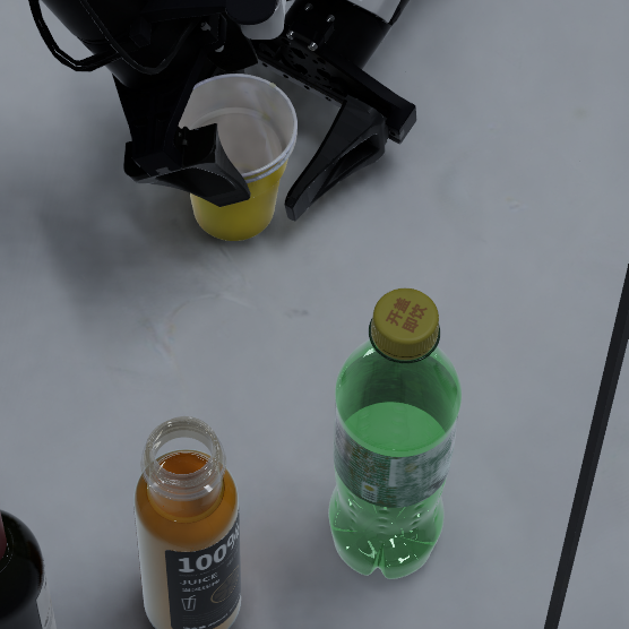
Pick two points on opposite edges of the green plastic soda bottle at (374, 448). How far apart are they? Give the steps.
True size: about 6.1 cm
Endpoints: (332, 444), (452, 456)
Size in the image = sqrt((452 - 332)^2 + (456 - 444)^2) = 121 px
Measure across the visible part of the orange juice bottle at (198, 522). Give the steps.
True size: about 5.3 cm
Endpoints: (135, 524), (239, 521)
Size in the image = sqrt((239 - 135)^2 + (524 - 521)^2) = 104 px
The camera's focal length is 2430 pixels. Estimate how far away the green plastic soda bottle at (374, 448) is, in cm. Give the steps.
Depth = focal length * true size / size in the image = 2430 * 6.1 / 121 = 122.5 cm
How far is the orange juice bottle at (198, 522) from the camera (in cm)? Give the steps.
Depth = focal length * true size / size in the image = 2430 * 5.3 / 104 = 123.8 cm
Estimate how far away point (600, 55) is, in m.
1.51
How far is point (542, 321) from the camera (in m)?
1.42
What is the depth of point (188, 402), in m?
1.39
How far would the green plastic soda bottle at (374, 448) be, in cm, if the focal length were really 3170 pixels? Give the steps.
Depth = focal length * true size / size in the image = 3170 * 6.1 / 121 = 159.8 cm
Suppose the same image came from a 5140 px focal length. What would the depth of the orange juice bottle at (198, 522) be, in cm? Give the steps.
Depth = focal length * true size / size in the image = 5140 * 5.3 / 104 = 261.9 cm
